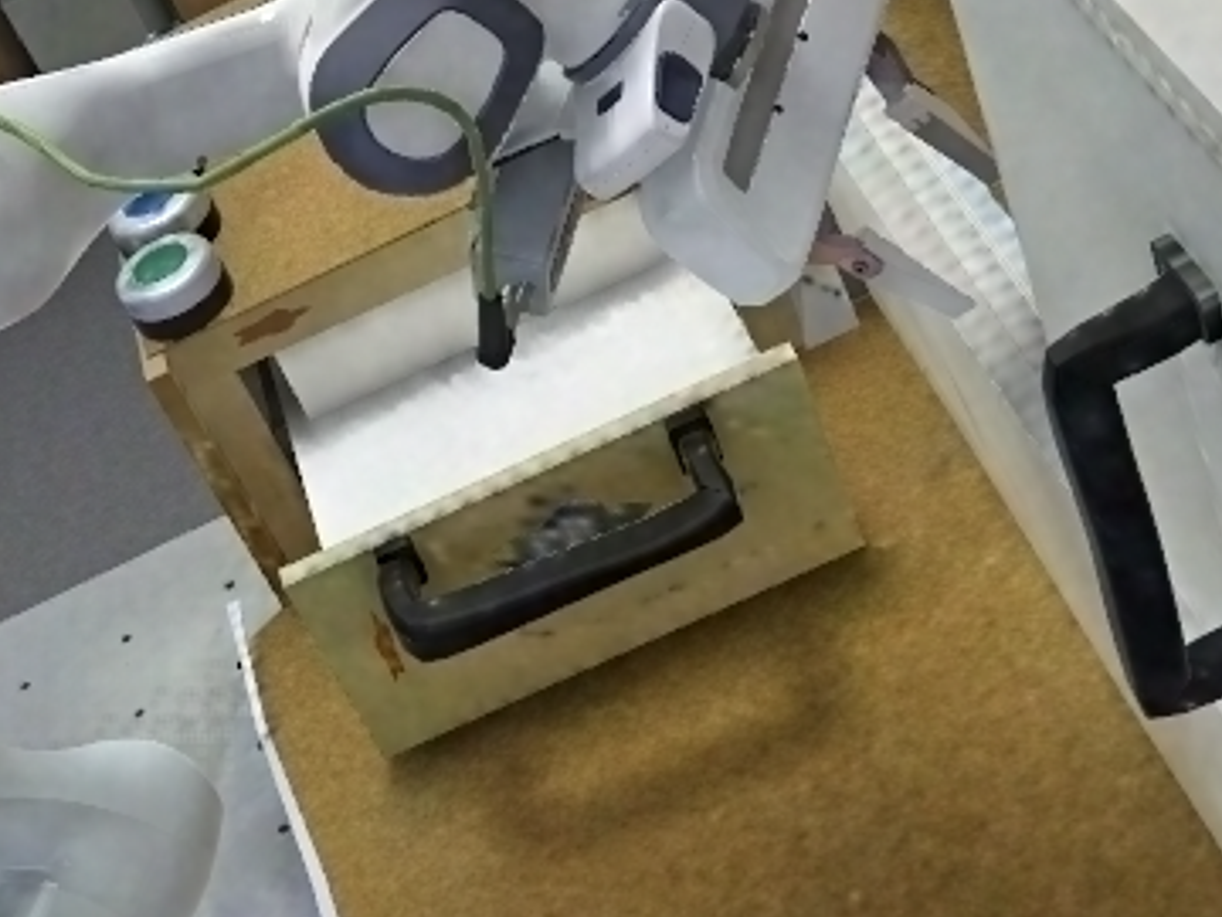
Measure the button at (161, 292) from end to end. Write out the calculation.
Actual span ~ 7.0 cm
Edges: (125, 311), (223, 262)
Span in pixels = sqrt((223 - 125)**2 + (311 - 262)**2) = 110 px
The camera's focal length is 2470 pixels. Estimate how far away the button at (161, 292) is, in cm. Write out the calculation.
Depth = focal length * actual span / span in pixels = 2470 * 7.0 / 110 = 157.2 cm
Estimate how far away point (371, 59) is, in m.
1.070
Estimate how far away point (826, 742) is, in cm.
145.9
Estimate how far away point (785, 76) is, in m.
1.137
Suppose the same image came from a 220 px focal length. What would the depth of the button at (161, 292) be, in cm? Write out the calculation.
Depth = focal length * actual span / span in pixels = 220 * 7.0 / 110 = 14.0 cm
